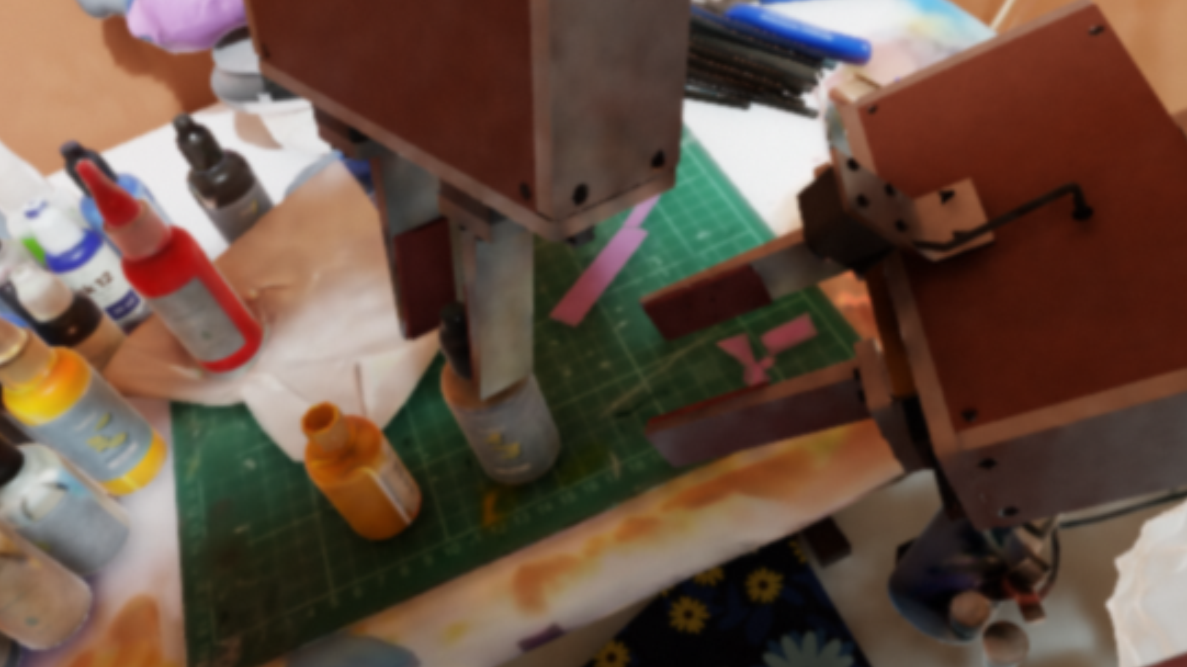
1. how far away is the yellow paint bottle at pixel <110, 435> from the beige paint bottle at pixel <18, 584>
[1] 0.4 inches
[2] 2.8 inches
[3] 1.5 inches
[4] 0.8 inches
2
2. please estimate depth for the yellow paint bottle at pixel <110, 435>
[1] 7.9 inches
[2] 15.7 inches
2
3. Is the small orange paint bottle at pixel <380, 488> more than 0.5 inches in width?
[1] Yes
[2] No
1
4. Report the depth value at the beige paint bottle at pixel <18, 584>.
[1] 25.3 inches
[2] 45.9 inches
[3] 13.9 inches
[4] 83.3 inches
3
